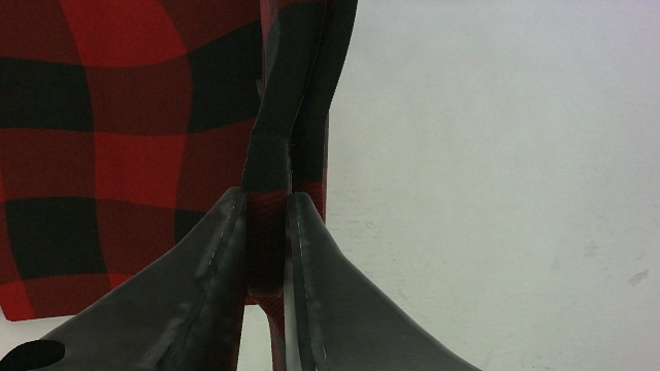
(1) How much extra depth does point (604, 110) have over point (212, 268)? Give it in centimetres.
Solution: 26.9 centimetres
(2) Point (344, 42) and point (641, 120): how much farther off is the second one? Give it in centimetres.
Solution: 22.5 centimetres
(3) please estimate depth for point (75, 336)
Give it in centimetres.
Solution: 7.3 centimetres
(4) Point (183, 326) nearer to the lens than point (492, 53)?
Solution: yes
